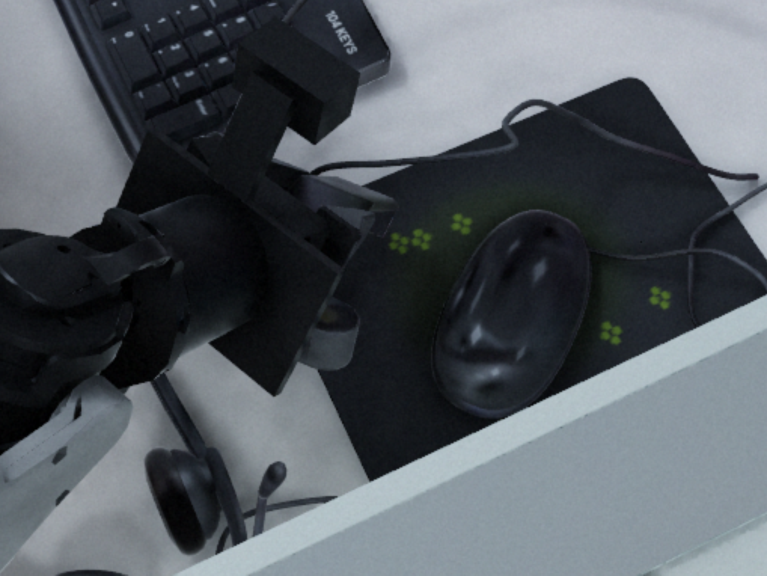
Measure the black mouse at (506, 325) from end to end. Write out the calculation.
Actual span ≈ 10.7 cm
Opposite edges: (464, 411), (561, 216)
Span in the image = sqrt((561 - 464)^2 + (411 - 216)^2) = 218 px
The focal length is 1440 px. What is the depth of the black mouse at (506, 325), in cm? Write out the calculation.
Distance from the camera = focal length * actual span / span in the image = 1440 * 10.7 / 218 = 70.7 cm
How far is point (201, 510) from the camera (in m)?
0.63
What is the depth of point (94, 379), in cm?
47.9
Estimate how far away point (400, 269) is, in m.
0.72
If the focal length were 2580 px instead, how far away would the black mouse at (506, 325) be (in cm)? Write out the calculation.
Distance from the camera = focal length * actual span / span in the image = 2580 * 10.7 / 218 = 126.6 cm
